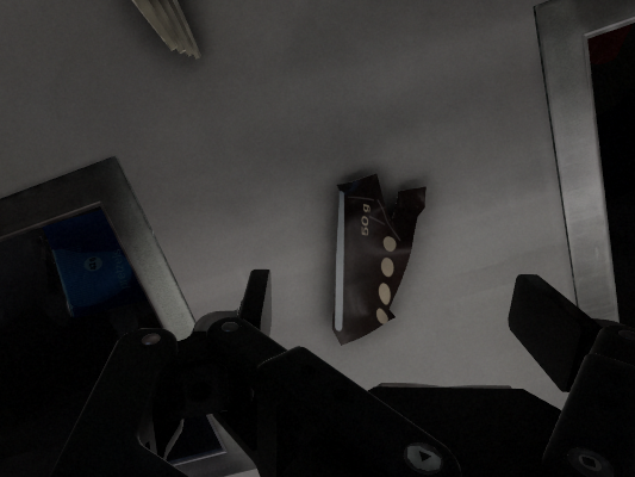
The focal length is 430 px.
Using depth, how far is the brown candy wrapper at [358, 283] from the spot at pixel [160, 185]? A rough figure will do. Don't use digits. ten centimetres
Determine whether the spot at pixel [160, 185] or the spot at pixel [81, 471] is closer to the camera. the spot at pixel [81, 471]
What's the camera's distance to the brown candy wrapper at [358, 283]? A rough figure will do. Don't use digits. twenty centimetres
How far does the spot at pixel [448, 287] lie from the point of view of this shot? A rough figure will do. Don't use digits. twenty-one centimetres
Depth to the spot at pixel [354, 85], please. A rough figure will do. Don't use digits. eighteen centimetres
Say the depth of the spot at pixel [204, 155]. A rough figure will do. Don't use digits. nineteen centimetres
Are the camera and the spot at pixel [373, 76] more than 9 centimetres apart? yes
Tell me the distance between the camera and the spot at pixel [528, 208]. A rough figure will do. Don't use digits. twenty centimetres
